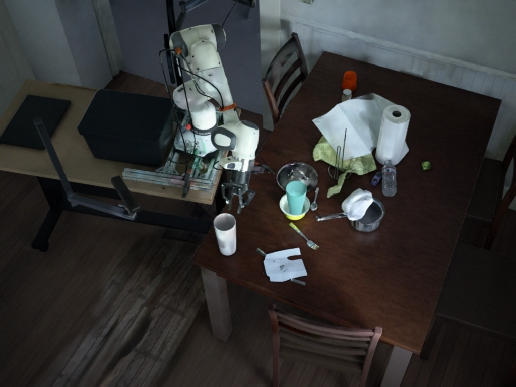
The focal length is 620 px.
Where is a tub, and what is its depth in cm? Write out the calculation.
Position in the image: (145, 124)
Edges: (80, 120), (173, 134)
Apparent span = sqrt((173 - 80)^2 + (134 - 120)^2) = 94 px
Physical span: about 43.5 cm
Distance = focal length * physical span / apparent span = 620 * 43.5 / 94 = 286.9 cm
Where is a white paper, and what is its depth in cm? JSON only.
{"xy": [361, 117], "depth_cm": 298.5}
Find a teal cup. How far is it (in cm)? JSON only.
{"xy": [293, 199], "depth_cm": 262.7}
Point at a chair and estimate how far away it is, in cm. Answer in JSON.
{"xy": [312, 330], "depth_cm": 234.3}
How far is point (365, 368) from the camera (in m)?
2.592
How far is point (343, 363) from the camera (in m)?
2.659
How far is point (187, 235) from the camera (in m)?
3.630
